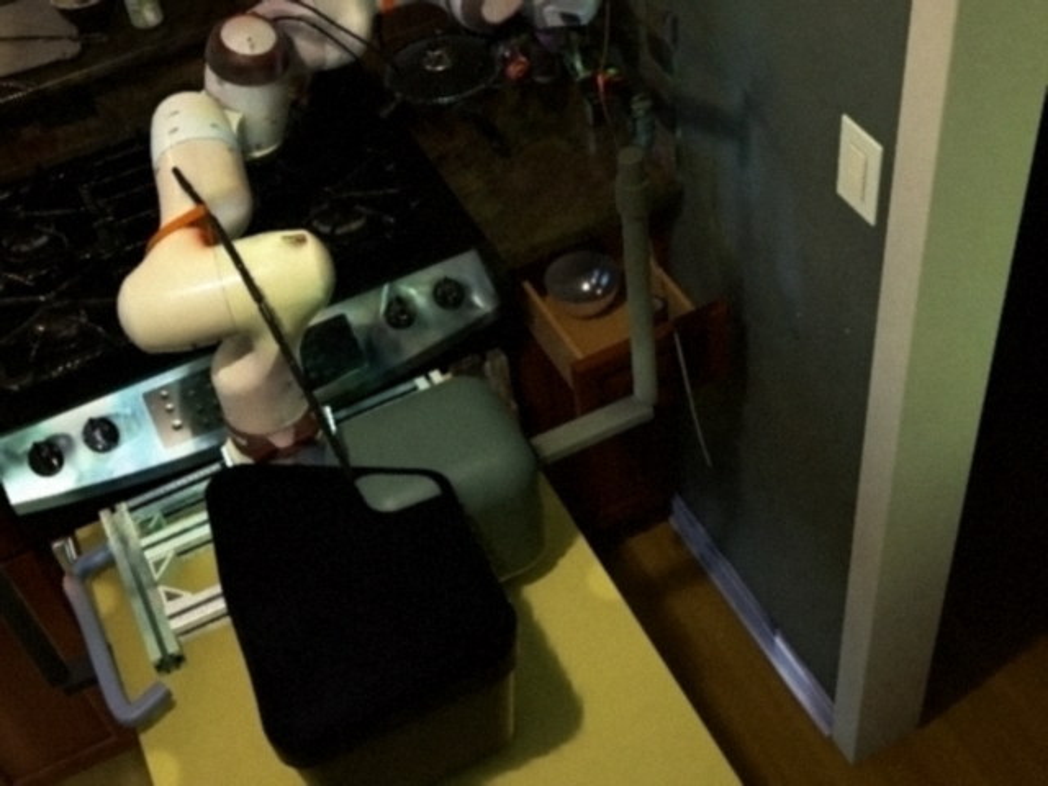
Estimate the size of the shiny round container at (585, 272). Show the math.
Real size ≈ 11.9 cm
Edge pixels: (543, 283), (618, 283)
Size in pixels = 618 - 543 = 75 px
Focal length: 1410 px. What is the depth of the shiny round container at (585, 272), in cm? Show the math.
Distance from the camera = focal length · real size / size in pixels = 1410 · 11.9 / 75 = 223.7 cm
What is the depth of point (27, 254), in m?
2.194
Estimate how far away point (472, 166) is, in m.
2.236
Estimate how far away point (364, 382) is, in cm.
202.5
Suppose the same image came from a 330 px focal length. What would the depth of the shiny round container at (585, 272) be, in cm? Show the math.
Distance from the camera = focal length · real size / size in pixels = 330 · 11.9 / 75 = 52.4 cm
